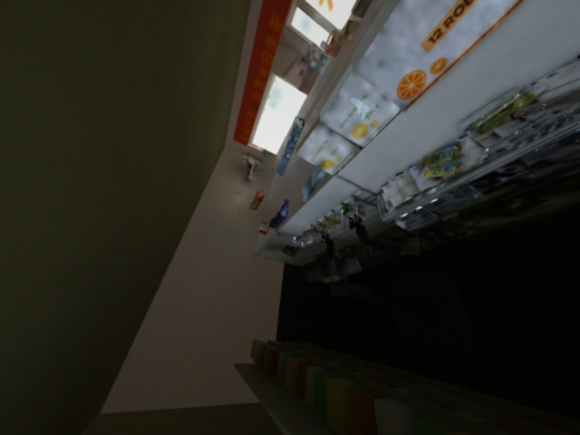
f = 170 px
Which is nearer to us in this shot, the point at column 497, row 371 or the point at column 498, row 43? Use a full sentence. Of the point at column 497, row 371 and the point at column 498, row 43, the lower depth value goes to the point at column 498, row 43.
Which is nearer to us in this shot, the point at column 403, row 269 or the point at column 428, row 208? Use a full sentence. Of the point at column 403, row 269 and the point at column 428, row 208, the lower depth value goes to the point at column 428, row 208.
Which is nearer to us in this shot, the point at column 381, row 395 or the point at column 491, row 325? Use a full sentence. Of the point at column 381, row 395 and the point at column 491, row 325, the lower depth value goes to the point at column 381, row 395.
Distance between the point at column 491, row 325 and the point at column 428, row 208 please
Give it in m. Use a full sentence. The segment joining the point at column 491, row 325 and the point at column 428, row 208 has a length of 1.13 meters.
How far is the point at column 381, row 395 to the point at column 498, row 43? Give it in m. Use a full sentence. The point at column 381, row 395 and the point at column 498, row 43 sit about 1.81 meters from each other.
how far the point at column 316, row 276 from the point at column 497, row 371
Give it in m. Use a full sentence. The 3D distance between the point at column 316, row 276 and the point at column 497, row 371 comes to 1.51 meters.
